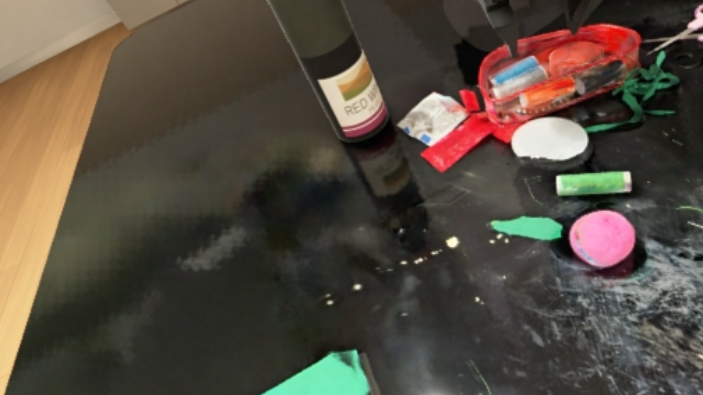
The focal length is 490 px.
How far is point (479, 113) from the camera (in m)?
0.535
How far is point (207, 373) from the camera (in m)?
0.438
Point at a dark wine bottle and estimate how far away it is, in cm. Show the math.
Position in the image: (364, 115)
Edges: (286, 37), (345, 7)
Size in the image = √((345 - 286)² + (37 - 7)²) = 66 px
Real size ≈ 6.8 cm
Depth = focal length · real size / size in the image = 490 · 6.8 / 66 = 50.5 cm
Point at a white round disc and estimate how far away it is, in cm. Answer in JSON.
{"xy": [550, 143], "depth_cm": 46.5}
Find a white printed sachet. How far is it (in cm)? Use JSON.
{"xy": [445, 110], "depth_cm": 55.7}
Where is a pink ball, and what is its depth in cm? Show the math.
Position in the image: (613, 235)
Edges: (581, 259), (623, 216)
Size in the image = √((623 - 581)² + (259 - 216)²) = 60 px
Real size ≈ 4.5 cm
Depth = focal length · real size / size in the image = 490 · 4.5 / 60 = 36.8 cm
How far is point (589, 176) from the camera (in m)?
0.411
